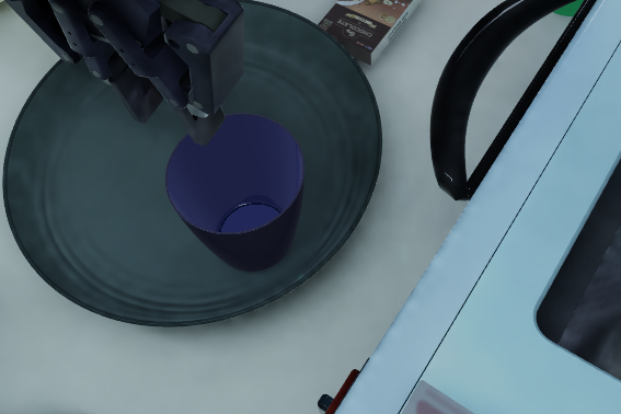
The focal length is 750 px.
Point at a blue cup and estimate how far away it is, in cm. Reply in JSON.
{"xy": [256, 161], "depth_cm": 46.5}
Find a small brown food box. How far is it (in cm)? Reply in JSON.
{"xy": [368, 11], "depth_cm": 55.6}
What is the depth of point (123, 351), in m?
0.46
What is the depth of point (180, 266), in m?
0.48
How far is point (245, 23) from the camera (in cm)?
55.8
